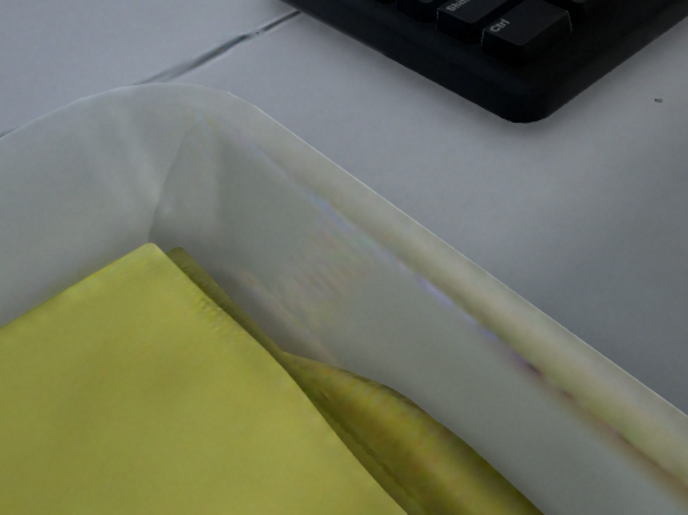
(1) Please compute the straight-line distance between the spot at 338,307 and the spot at 547,0. Use inches. Reply in plain English.
Solution: As the crow flies, the spot at 338,307 to the spot at 547,0 is 5.5 inches.
(2) Please compute the straight-line distance between the spot at 397,86 and the spot at 47,350. Use inches. Reply in plain English.
Solution: As the crow flies, the spot at 397,86 to the spot at 47,350 is 5.6 inches.
(3) Please compute the straight-line distance between the spot at 47,218 and the spot at 401,386. Use inches. Reply in plain English.
Solution: As the crow flies, the spot at 47,218 to the spot at 401,386 is 3.4 inches.
(4) Compare the spot at 47,350 with the spot at 397,86: which one is closer to the camera? Reply in plain English.
Solution: For the spot at 47,350 versus the spot at 397,86, closer to the camera is the spot at 47,350.
(5) Find the depth of the spot at 401,386. Use inches. Reply in plain English.
Solution: The z-distance from the camera to the spot at 401,386 is 5.2 inches.
(6) Would you say the spot at 123,266 sits under 3.6 inches away from the camera? Write 1 for yes and 0 for no.
Solution: 0
